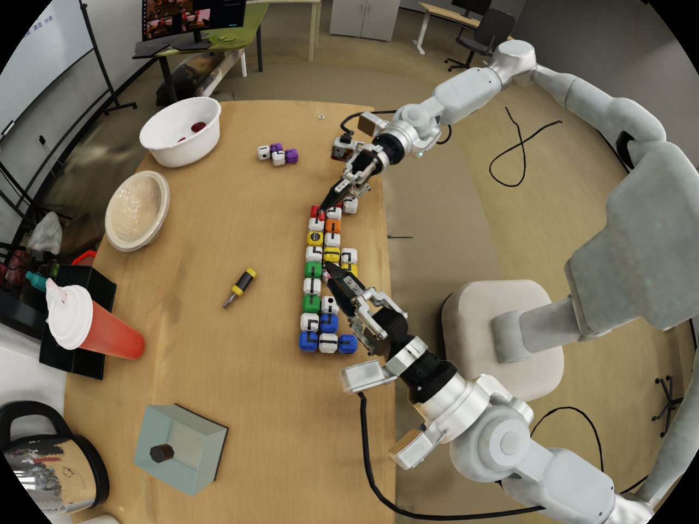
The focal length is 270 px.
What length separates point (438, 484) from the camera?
89.5 centimetres

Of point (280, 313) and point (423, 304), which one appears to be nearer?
point (280, 313)

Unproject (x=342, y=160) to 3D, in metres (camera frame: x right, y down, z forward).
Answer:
(-0.014, -0.188, 0.481)

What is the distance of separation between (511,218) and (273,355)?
1.839m

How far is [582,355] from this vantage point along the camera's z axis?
1.253m

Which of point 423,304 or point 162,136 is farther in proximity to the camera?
point 423,304

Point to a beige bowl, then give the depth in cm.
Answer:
(130, 202), 48.3 cm

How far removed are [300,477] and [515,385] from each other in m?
0.937

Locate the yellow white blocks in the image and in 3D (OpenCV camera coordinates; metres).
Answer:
(348, 255), at (-0.001, -0.012, 0.491)

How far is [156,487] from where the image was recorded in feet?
0.889

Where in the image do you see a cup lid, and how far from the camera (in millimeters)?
(66,318), 215 millimeters

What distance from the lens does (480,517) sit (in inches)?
7.07

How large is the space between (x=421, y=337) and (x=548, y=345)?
58.5cm

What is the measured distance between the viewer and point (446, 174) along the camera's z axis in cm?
176.2

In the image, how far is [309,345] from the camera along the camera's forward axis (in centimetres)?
41.0

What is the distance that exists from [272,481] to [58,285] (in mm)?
533

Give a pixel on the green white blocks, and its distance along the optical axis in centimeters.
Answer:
(312, 285), 45.7 centimeters

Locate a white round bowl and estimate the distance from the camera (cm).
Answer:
(161, 142), 61.0 cm

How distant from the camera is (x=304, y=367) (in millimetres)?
420

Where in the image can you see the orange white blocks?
(331,234)

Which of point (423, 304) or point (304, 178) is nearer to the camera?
point (304, 178)

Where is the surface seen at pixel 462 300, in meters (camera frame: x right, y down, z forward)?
(0.465, 0.158, 1.048)

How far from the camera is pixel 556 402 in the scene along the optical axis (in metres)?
1.107
